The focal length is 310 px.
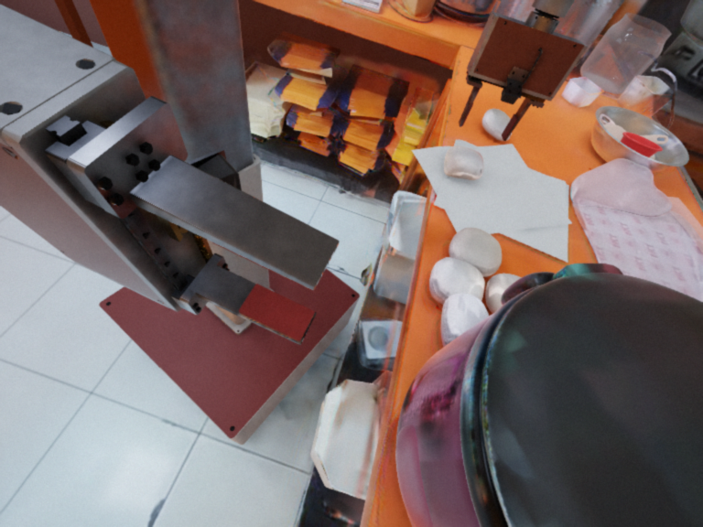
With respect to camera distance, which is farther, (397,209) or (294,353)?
(397,209)

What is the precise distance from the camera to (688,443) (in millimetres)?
160

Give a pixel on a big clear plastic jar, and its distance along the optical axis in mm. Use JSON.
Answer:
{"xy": [617, 68], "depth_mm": 1021}

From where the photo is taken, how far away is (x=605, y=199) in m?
0.703

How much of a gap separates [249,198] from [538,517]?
206 mm

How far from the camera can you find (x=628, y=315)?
8.28 inches

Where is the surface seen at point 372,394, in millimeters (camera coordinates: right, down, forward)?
(62, 394, 931)

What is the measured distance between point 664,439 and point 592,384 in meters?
0.036

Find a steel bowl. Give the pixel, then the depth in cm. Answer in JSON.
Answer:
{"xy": [674, 158], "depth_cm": 78.3}

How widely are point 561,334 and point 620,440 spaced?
6.2cm

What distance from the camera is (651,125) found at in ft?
2.756

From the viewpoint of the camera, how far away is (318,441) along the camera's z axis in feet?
2.678

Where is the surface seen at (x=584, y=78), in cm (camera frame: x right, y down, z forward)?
(73.8, -58.8, 98.4)

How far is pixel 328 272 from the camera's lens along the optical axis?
1.138 m

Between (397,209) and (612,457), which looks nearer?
(612,457)

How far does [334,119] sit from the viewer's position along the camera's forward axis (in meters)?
1.565

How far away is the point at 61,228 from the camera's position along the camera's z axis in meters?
0.147

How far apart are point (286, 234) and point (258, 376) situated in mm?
890

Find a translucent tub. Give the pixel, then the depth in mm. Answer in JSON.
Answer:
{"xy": [641, 102], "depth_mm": 985}

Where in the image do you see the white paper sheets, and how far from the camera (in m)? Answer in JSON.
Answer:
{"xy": [504, 169], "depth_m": 0.704}
